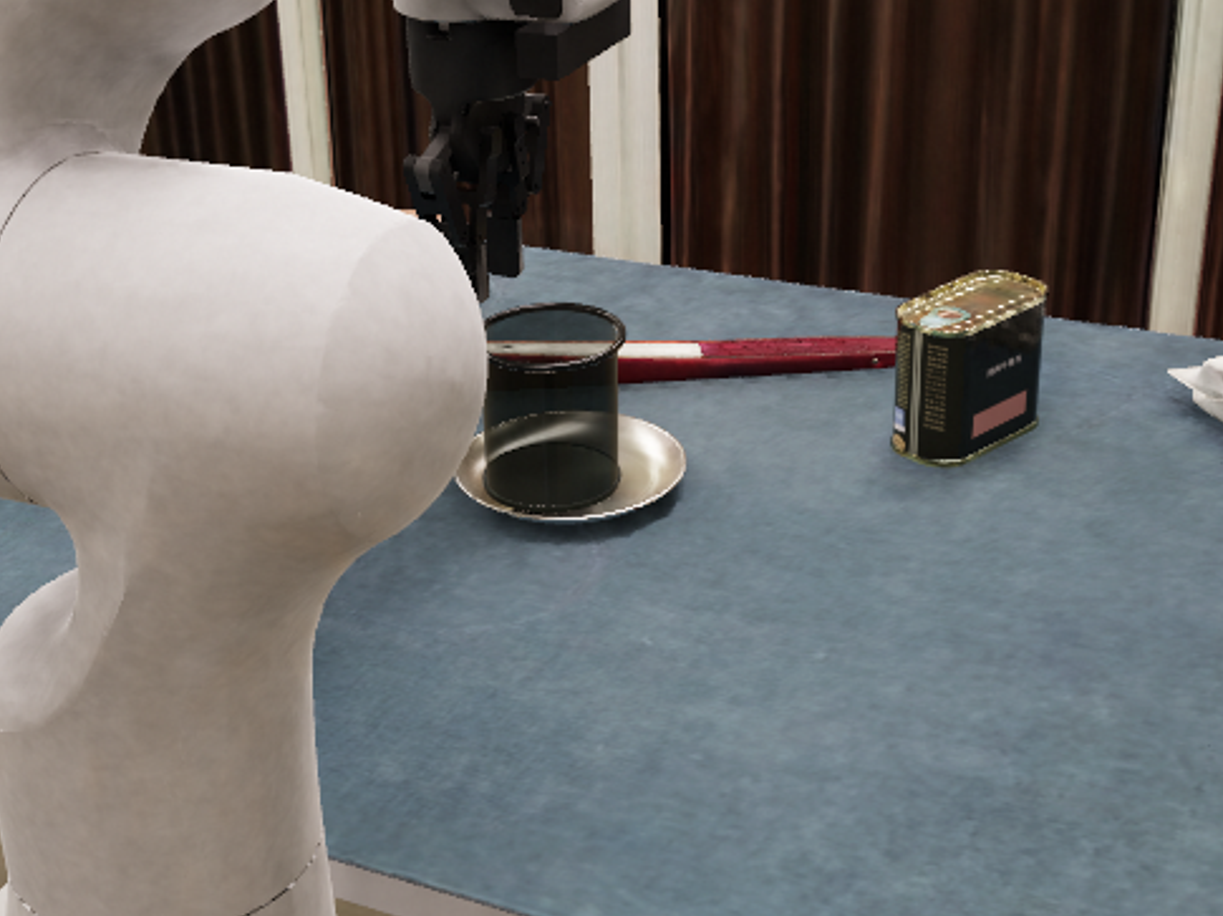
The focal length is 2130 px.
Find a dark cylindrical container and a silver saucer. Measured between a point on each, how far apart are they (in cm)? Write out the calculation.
Dark cylindrical container: pixel (545, 377), depth ≈ 121.4 cm
Silver saucer: pixel (664, 455), depth ≈ 130.1 cm
Offset in the image plane ≈ 8.8 cm
Depth offset = 130.1 - 121.4 = 8.7 cm
Straight-line distance = √(offset in the image plane² + depth offset²) = √(8.8² + 8.7²) = 12.4 cm
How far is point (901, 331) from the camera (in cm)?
126.4
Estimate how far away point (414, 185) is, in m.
1.197
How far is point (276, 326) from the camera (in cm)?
56.9
